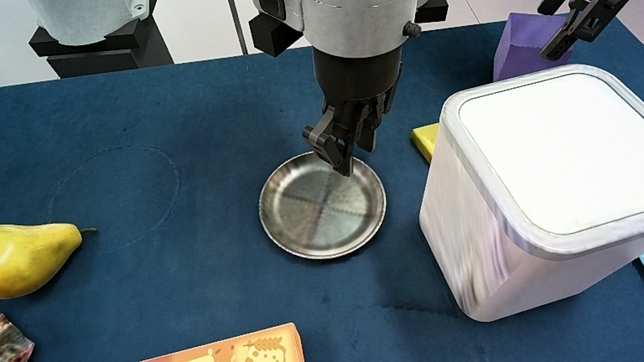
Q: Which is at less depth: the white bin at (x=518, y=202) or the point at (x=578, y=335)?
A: the white bin at (x=518, y=202)
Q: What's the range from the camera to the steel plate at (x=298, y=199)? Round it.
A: around 44 cm
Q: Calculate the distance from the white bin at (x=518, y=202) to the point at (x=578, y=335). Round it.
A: around 20 cm
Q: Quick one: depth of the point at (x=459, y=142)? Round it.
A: around 26 cm
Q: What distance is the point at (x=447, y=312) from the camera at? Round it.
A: around 36 cm
